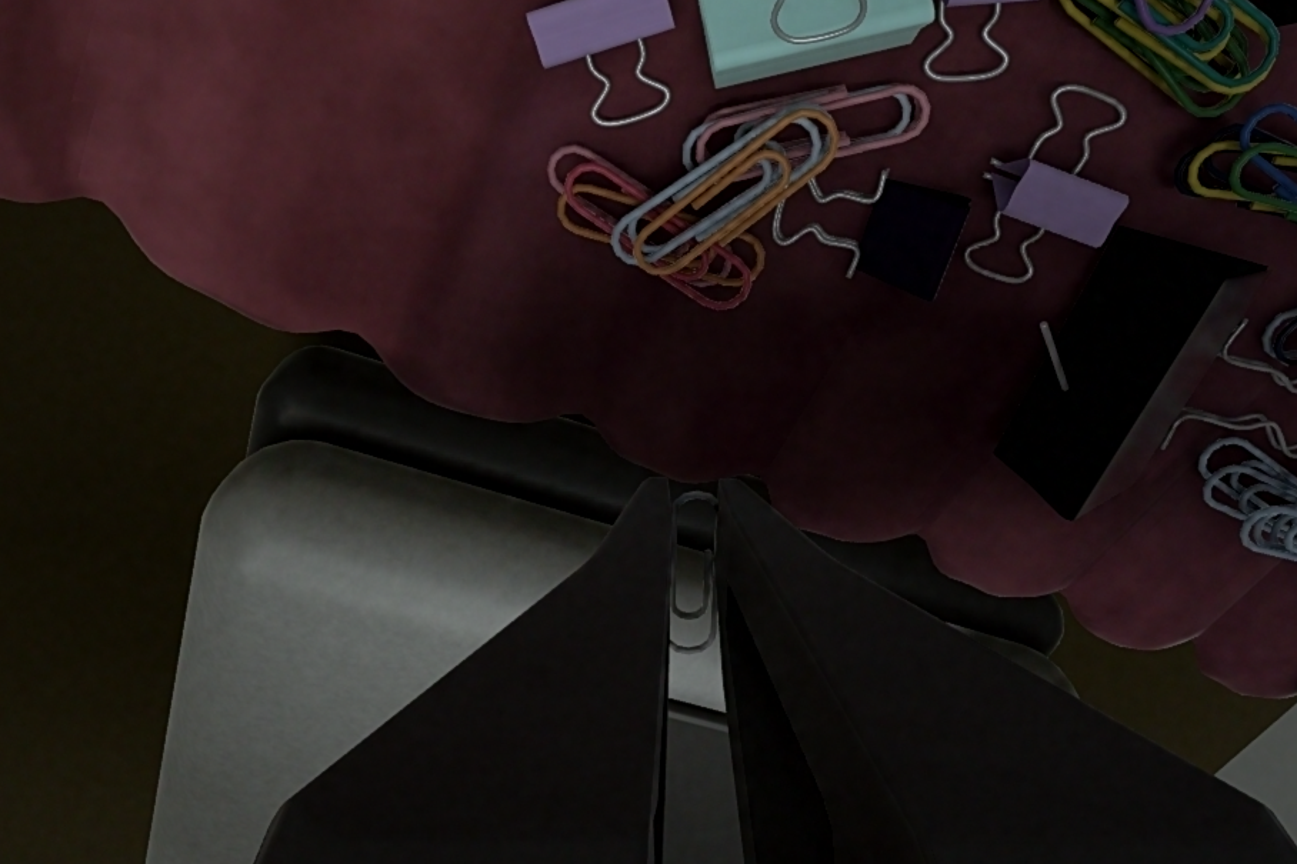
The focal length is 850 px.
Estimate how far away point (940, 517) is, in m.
0.146
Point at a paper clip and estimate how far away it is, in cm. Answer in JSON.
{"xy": [713, 633], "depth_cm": 12.4}
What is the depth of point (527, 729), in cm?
5.0
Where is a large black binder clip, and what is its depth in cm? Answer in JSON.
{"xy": [1134, 347], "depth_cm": 11.3}
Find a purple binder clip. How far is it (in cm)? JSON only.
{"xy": [1066, 197], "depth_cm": 10.7}
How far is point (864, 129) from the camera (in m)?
0.113
